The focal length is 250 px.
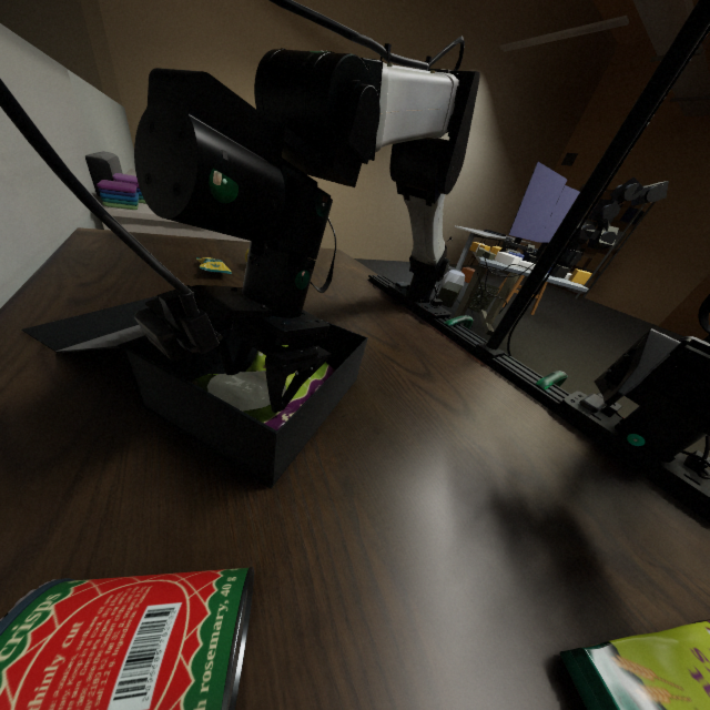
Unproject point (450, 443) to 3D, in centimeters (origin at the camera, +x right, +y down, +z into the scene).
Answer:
(12.6, 11.6, 33.2)

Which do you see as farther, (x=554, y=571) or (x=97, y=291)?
(x=97, y=291)

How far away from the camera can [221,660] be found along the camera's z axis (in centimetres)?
11.3

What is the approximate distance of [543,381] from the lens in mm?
454

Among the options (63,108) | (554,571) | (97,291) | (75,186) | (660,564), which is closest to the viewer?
(75,186)

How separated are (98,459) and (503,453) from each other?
446 millimetres

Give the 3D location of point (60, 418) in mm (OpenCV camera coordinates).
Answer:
(-298, 64, 255)

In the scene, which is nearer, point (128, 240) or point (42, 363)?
point (128, 240)

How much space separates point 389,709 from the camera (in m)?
0.152

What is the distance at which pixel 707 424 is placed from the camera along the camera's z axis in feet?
0.717

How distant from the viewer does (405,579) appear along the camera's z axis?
0.205m

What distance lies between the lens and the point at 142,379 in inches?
10.12

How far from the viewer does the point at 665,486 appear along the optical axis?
336mm

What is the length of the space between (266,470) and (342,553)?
0.094 metres

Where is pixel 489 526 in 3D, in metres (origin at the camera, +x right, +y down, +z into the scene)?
(0.135, 0.172, 0.253)

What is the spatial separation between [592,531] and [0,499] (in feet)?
1.768

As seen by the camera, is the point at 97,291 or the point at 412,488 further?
the point at 97,291

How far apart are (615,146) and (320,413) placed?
53.6 cm

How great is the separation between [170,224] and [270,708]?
1.361m

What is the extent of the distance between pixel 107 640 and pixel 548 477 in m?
0.410

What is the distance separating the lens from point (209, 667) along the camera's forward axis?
4.39 inches

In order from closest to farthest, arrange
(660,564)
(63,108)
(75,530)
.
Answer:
(75,530) < (660,564) < (63,108)

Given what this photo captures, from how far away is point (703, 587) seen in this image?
246 mm
